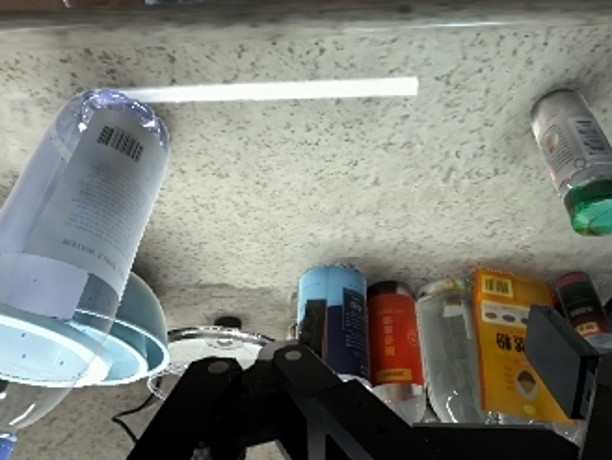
From this vantage point, how far off is the clear plastic bottle located at (x=41, y=246)? Measure in cm. Return JSON.
Answer: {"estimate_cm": 25.2}
Estimate the camera's range to the spot at pixel (x=352, y=174). Measure in cm. Return JSON.
Answer: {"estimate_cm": 39.8}
Need depth of the spot at pixel (x=538, y=431) from the camera. Measure in cm. Return JSON.
Answer: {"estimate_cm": 8.8}
